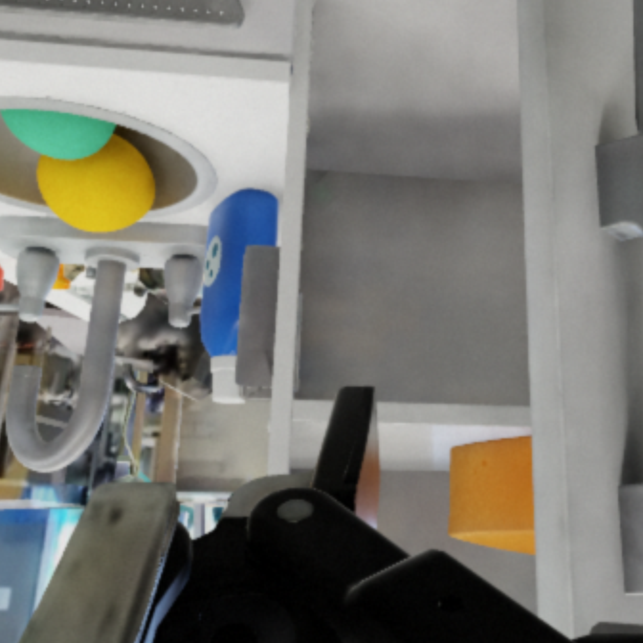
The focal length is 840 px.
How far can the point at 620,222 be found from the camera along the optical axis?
22.6 centimetres

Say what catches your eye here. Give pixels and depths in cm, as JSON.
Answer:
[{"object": "tap spout", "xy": [94, 391], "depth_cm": 58.0}, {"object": "tap knob", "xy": [31, 284], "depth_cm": 59.5}]

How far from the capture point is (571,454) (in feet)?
0.65

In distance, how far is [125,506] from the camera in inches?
4.15

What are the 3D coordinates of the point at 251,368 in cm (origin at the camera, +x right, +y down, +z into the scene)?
(-3.2, 2.1, 40.0)

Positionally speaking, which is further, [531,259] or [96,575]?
[531,259]

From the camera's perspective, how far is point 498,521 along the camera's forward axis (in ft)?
1.33

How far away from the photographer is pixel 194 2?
404 millimetres

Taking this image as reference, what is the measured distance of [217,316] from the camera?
0.51 metres

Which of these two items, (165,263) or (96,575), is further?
(165,263)

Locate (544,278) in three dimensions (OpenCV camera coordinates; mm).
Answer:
(57, -11, 210)

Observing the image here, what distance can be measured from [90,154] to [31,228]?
0.371 feet

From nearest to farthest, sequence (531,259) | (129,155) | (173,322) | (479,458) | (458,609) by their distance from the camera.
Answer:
(458,609) → (531,259) → (479,458) → (129,155) → (173,322)

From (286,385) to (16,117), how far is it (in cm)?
22.5

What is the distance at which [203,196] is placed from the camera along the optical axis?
1.745 ft

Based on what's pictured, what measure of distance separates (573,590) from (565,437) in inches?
1.34

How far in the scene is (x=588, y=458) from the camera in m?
0.20

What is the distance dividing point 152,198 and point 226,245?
0.06 m
